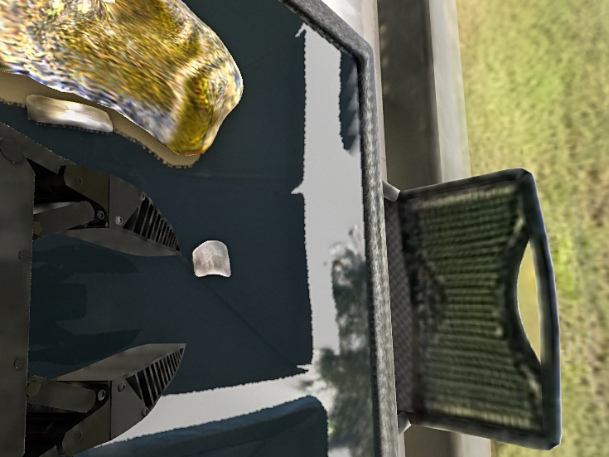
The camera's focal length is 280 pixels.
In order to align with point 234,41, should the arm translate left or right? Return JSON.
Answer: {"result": "right"}
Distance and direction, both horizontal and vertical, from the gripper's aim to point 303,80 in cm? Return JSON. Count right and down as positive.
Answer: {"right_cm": 7.7, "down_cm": -26.5}
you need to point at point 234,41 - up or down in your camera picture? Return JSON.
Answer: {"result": "up"}
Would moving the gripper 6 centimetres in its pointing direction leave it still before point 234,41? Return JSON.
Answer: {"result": true}
